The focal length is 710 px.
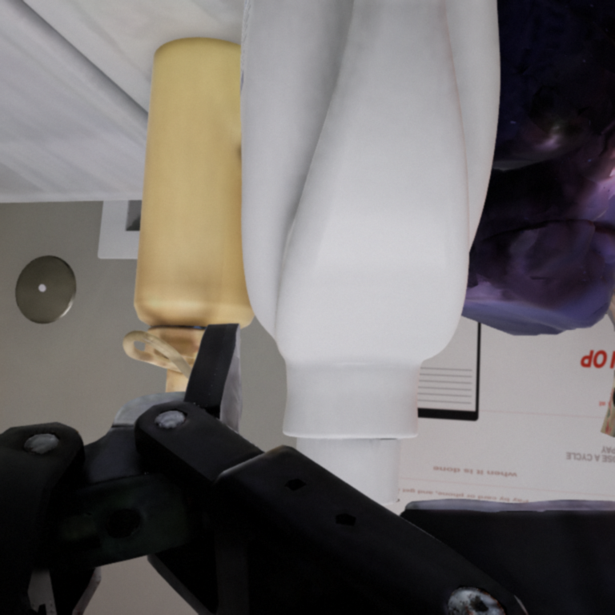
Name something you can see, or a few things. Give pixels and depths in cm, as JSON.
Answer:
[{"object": "white detergent bottle", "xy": [391, 162], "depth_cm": 21.6}]

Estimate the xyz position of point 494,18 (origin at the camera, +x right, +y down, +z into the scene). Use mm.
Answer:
(72, -112, 273)

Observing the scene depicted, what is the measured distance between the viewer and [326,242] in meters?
0.225

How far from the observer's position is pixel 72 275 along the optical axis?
1092 mm

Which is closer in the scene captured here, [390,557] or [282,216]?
[390,557]

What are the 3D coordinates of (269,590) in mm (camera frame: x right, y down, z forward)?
(-5, 39, 96)

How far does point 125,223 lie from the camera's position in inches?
42.56

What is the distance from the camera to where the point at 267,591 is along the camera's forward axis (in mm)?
96

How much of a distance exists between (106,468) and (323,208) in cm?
13.1

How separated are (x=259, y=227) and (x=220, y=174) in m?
0.228

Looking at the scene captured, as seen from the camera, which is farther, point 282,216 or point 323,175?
point 282,216

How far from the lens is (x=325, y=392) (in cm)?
27.9

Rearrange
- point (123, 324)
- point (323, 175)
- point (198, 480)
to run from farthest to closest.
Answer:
point (123, 324), point (323, 175), point (198, 480)

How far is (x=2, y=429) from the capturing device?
108.2 cm

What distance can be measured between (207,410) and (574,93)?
10.43 inches

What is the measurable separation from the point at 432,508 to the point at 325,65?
0.199 meters

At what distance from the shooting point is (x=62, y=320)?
3.563 feet

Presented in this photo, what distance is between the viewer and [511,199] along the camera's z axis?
383mm
